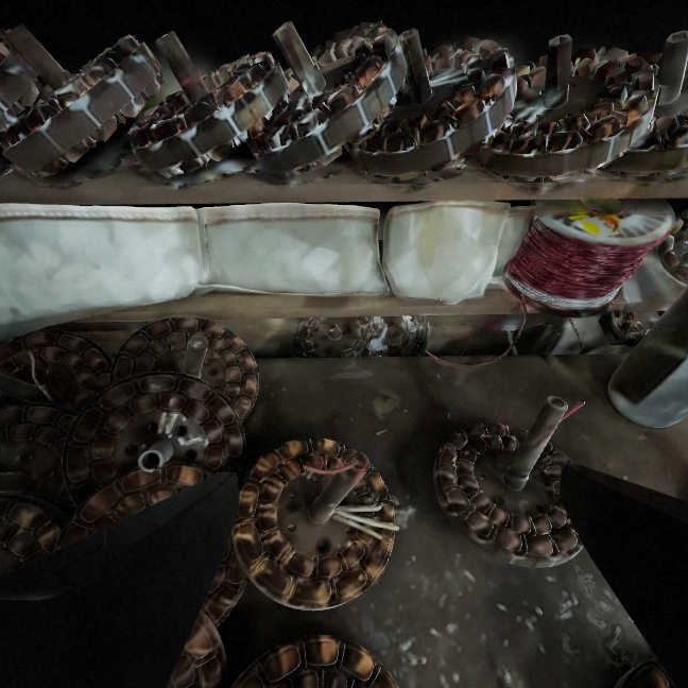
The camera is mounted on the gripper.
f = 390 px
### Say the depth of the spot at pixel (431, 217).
around 0.338 meters

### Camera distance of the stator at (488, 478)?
around 0.333 meters

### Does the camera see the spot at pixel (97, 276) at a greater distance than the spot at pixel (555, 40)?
yep

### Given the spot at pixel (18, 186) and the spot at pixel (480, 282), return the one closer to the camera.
the spot at pixel (18, 186)

